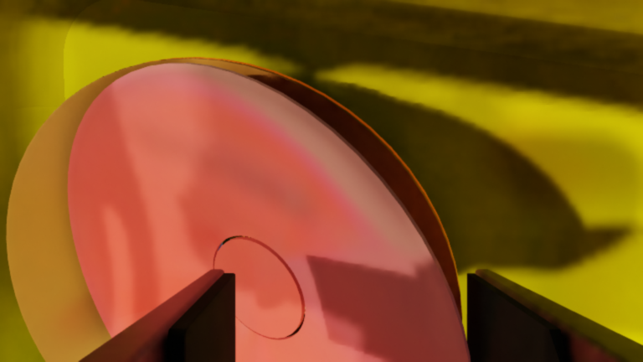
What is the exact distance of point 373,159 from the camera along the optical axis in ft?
0.548

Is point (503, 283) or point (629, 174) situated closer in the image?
point (503, 283)

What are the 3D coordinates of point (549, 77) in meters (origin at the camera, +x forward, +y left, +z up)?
(0.189, -0.084, 0.038)

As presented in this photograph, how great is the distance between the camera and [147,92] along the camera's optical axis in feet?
0.530

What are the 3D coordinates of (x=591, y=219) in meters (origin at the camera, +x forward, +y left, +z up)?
(0.201, -0.106, -0.015)

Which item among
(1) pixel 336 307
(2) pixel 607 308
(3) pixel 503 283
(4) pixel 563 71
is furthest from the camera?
(2) pixel 607 308

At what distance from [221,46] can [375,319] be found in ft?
0.424

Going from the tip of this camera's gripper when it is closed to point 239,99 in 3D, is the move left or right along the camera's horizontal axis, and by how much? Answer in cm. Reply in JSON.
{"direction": "left", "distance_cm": 3.0}

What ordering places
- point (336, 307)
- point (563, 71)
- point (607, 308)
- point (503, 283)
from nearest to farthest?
1. point (503, 283)
2. point (336, 307)
3. point (563, 71)
4. point (607, 308)

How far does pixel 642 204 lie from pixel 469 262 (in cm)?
6.9

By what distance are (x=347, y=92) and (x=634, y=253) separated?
129mm

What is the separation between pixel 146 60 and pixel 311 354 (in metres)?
0.142

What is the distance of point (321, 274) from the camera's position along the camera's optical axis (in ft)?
0.539

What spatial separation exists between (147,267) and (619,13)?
7.24 inches

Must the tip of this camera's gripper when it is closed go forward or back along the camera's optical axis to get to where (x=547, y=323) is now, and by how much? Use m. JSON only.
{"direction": "back", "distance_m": 0.048}

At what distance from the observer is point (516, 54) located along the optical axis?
0.189 metres

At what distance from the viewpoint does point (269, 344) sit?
0.196 m

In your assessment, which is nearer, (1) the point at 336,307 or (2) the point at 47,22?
(1) the point at 336,307

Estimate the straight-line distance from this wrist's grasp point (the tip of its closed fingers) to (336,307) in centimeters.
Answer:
2.6

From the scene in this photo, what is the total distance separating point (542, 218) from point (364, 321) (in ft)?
0.308

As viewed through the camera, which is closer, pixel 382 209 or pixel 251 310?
pixel 382 209

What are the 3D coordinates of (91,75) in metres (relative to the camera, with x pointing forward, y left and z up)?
(0.233, 0.104, 0.048)

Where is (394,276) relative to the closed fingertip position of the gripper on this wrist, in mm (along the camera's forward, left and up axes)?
(-2, -12, 13)

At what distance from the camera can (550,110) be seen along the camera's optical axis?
193mm

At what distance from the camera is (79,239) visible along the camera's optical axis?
21.5 cm

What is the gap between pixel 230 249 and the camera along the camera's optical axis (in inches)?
7.40

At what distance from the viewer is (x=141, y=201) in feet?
0.644
